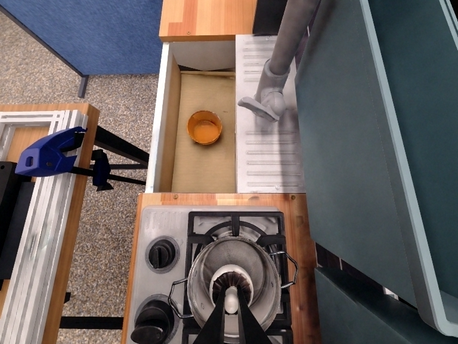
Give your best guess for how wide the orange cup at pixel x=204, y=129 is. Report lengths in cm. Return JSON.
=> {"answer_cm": 8}
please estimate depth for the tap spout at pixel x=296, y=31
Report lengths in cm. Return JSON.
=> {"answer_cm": 13}
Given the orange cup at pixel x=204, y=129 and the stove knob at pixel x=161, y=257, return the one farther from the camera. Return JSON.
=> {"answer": "orange cup"}
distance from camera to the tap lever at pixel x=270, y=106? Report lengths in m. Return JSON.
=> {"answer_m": 0.19}
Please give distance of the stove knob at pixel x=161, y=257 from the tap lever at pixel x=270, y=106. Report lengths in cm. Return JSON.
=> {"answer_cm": 25}
